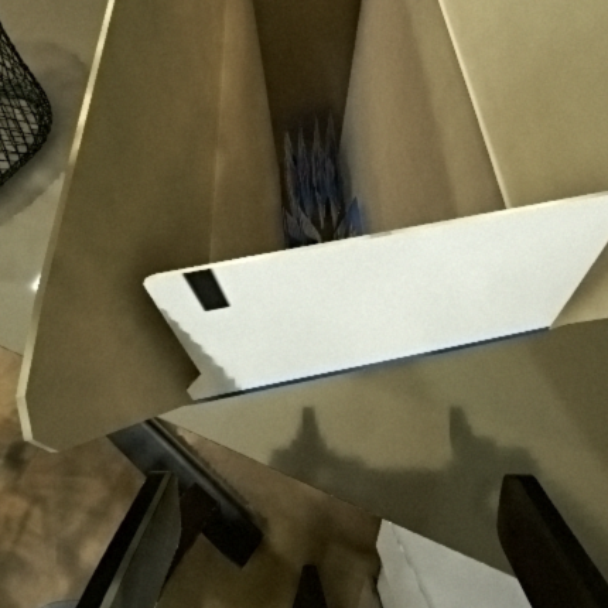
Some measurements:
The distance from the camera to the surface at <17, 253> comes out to 29 cm.
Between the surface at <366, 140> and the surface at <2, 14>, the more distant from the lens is the surface at <2, 14>.
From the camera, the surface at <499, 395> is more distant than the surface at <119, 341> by 23 cm.
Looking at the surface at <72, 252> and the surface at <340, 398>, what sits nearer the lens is the surface at <72, 252>.
